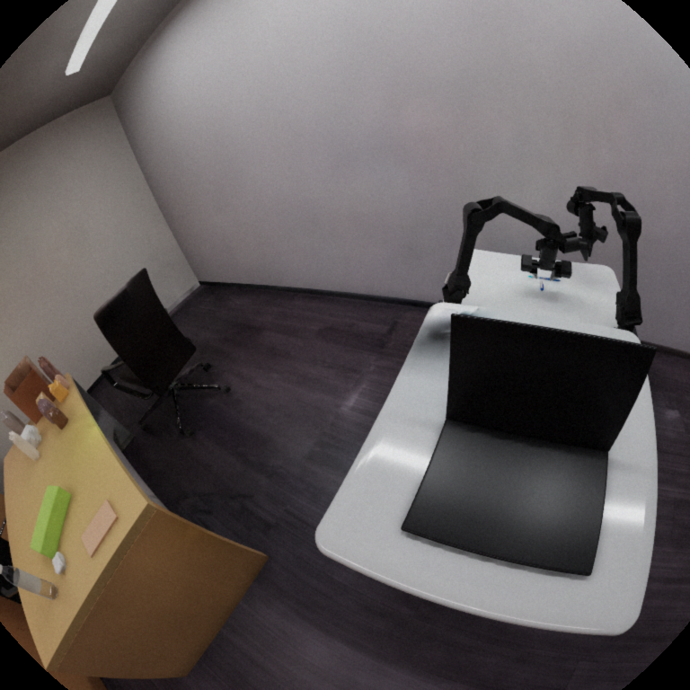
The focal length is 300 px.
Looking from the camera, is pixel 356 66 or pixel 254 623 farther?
pixel 356 66

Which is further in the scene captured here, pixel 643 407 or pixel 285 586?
pixel 285 586

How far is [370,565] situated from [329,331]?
1.820m

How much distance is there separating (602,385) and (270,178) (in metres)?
2.252

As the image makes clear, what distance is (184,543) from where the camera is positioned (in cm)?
74.4

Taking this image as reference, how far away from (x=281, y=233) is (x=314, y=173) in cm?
66.7

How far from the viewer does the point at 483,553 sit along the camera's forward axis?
0.400 meters

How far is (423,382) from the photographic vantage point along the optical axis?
0.735m

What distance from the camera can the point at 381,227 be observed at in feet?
6.020

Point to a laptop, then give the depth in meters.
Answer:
(508, 456), 0.514 meters

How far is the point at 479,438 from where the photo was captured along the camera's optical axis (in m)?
0.564

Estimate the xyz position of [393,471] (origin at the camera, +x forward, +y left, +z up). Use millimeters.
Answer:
(591, -102, -262)

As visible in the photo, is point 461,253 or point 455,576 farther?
point 461,253

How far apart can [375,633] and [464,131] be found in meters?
2.223

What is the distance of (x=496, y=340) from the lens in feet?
1.554

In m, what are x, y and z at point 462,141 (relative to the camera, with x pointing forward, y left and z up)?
(1.197, -0.580, 1.006)

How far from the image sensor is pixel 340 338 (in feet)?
6.948

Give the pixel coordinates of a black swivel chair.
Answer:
[143,322]

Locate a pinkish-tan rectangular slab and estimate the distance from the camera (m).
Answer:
[91, 543], 0.543 m

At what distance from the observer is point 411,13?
30.66 inches
